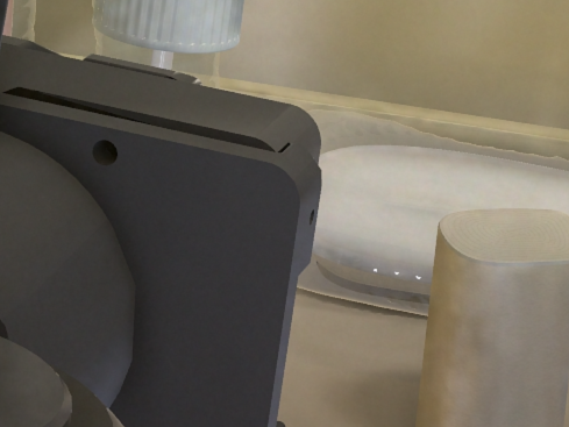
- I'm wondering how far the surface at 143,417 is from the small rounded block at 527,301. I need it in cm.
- Around 53.7 cm.
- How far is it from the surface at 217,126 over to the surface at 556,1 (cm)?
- Around 75.1 cm.
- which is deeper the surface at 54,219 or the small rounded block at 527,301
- The small rounded block at 527,301.
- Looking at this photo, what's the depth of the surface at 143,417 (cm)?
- Around 37.3 cm.
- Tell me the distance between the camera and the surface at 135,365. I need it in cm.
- Around 37.1 cm.
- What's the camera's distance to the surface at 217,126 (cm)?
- Around 36.7 cm.
